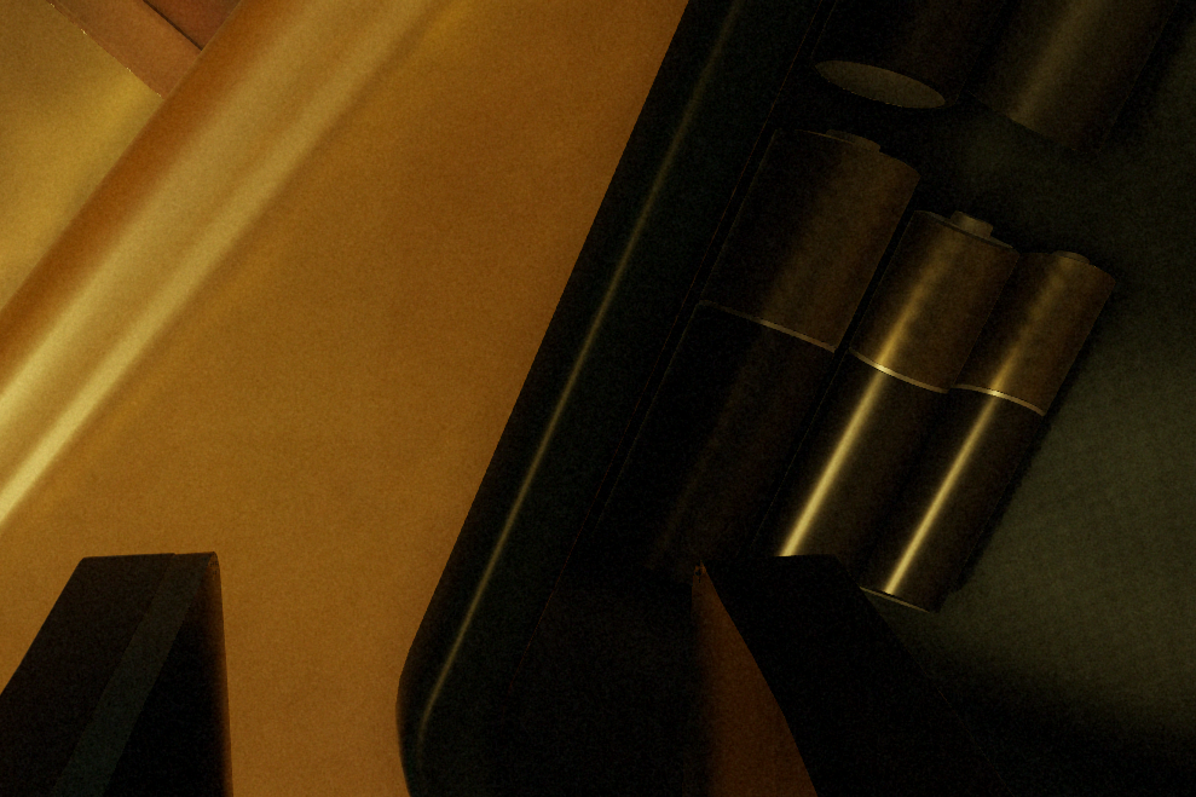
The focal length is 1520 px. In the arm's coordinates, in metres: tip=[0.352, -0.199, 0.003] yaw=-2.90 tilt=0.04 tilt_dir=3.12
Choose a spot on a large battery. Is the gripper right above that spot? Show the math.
Large battery: at (845, 225)
Where the gripper would land: (404, 315)
Error right in the image ≈ 0.044 m
Error up in the image ≈ 0.012 m
Image right, in the arm's axes = (cos(yaw), sin(yaw)) = (cos(-2.90), sin(-2.90)) = (-0.971, -0.239)
Image up, in the arm's axes = (-sin(yaw), cos(yaw)) = (0.239, -0.971)
Move = error right × image right + error up × image up = 0.044 × (-0.971, -0.239) + 0.012 × (0.239, -0.971) = (-0.040, -0.022) m
Target = tip + move = (0.352, -0.199) + (-0.040, -0.022) = (0.312, -0.221) m
Distance to move = √((-0.040)² + (-0.022)²) = 0.046 m
Lined up (within 0.02 m)? 0.046 ≥ 0.02, so no
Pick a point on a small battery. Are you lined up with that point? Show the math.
Small battery: at (935, 273)
Where the gripper would land: (404, 315)
Error right in the image ≈ 0.056 m
Error up in the image ≈ 0.006 m
Image right, in the arm's axes = (cos(yaw), sin(yaw)) = (cos(-2.90), sin(-2.90)) = (-0.971, -0.239)
Image up, in the arm's axes = (-sin(yaw), cos(yaw)) = (0.239, -0.971)
Move = error right × image right + error up × image up = 0.056 × (-0.971, -0.239) + 0.006 × (0.239, -0.971) = (-0.053, -0.019) m
Target = tip + move = (0.352, -0.199) + (-0.053, -0.019) = (0.299, -0.218) m
Distance to move = √((-0.053)² + (-0.019)²) = 0.056 m
Lined up (within 0.02 m)? 0.056 ≥ 0.02, so no
